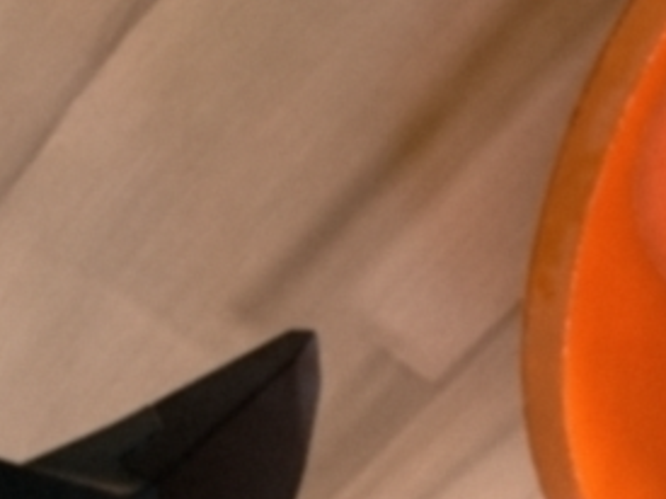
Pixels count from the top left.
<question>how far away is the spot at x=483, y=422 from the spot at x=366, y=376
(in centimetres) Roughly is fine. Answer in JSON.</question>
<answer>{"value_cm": 4}</answer>
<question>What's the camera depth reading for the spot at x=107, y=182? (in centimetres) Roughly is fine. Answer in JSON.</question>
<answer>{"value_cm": 21}</answer>
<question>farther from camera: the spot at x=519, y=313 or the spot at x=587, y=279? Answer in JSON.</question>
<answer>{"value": "spot at x=519, y=313"}</answer>
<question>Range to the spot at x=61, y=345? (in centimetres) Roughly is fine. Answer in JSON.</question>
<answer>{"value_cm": 23}</answer>
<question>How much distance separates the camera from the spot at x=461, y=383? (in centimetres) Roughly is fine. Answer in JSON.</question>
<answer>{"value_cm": 24}</answer>
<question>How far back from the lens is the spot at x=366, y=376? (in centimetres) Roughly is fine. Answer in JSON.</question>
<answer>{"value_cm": 24}</answer>
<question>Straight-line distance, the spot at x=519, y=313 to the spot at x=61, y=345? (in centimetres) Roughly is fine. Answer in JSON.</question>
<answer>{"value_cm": 14}</answer>
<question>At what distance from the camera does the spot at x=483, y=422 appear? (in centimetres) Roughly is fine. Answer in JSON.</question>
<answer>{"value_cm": 25}</answer>
